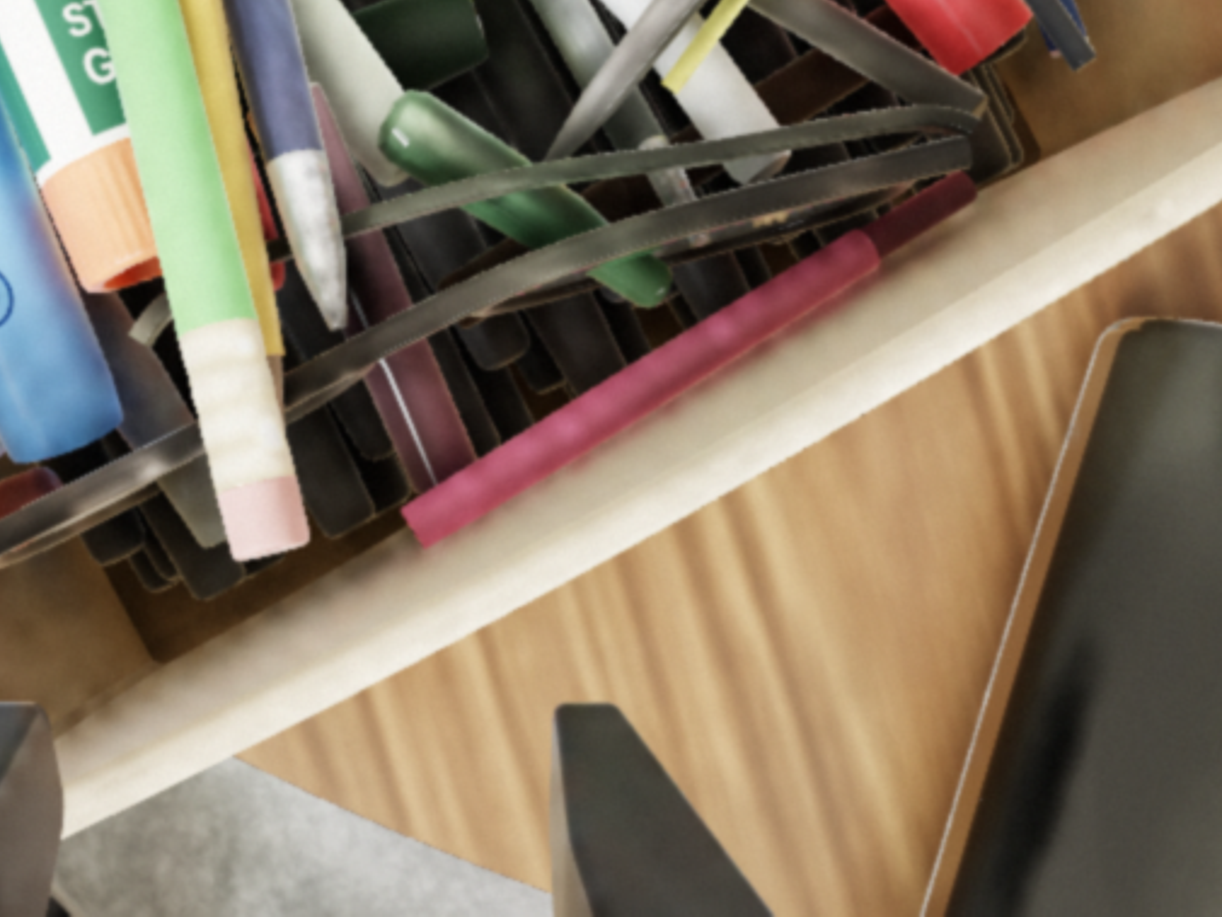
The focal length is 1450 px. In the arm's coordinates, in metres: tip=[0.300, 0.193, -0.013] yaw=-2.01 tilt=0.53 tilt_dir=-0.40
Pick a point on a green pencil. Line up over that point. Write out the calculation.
Green pencil: pixel (221, 306)
Spot straight below the gripper: (373, 654)
Gap right in the image ≈ -0.019 m
Gap up in the image ≈ 0.036 m
Image right, in the arm's axes = (cos(yaw), sin(yaw)) = (cos(-2.01), sin(-2.01)) = (-0.425, -0.905)
Image up, in the arm's axes = (-sin(yaw), cos(yaw)) = (0.905, -0.425)
Move = gap right * image right + gap up * image up = -0.019 * (-0.425, -0.905) + 0.036 * (0.905, -0.425) = (0.041, 0.002) m
Goal = tip + move = (0.300, 0.193) + (0.041, 0.002) = (0.341, 0.195) m
Length of the move = sqrt(0.041^2 + 0.002^2) = 0.041 m
Lined up before the move (within 0.02 m)? 0.041 >= 0.02, so no
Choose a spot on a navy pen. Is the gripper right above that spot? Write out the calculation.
Navy pen: pixel (248, 10)
Spot straight below the gripper: (373, 654)
Gap right in the image ≈ -0.018 m
Gap up in the image ≈ 0.073 m
Image right, in the arm's axes = (cos(yaw), sin(yaw)) = (cos(-2.01), sin(-2.01)) = (-0.425, -0.905)
Image up, in the arm's axes = (-sin(yaw), cos(yaw)) = (0.905, -0.425)
Move = gap right * image right + gap up * image up = -0.018 * (-0.425, -0.905) + 0.073 * (0.905, -0.425) = (0.074, -0.015) m
Goal = tip + move = (0.300, 0.193) + (0.074, -0.015) = (0.374, 0.178) m
Length of the move = sqrt(0.074^2 + (-0.015)^2) = 0.076 m
Lined up (within 0.02 m)? 0.076 >= 0.02, so no
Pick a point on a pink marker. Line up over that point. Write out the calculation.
Pink marker: pixel (758, 313)
Spot straight below the gripper: (373, 654)
Gap right in the image ≈ 0.047 m
Gap up in the image ≈ 0.039 m
Image right, in the arm's axes = (cos(yaw), sin(yaw)) = (cos(-2.01), sin(-2.01)) = (-0.425, -0.905)
Image up, in the arm's axes = (-sin(yaw), cos(yaw)) = (0.905, -0.425)
Move = gap right * image right + gap up * image up = 0.047 * (-0.425, -0.905) + 0.039 * (0.905, -0.425) = (0.015, -0.059) m
Goal = tip + move = (0.300, 0.193) + (0.015, -0.059) = (0.315, 0.134) m
Length of the move = sqrt(0.015^2 + (-0.059)^2) = 0.061 m
Lined up before the move (within 0.02 m)? 0.061 >= 0.02, so no
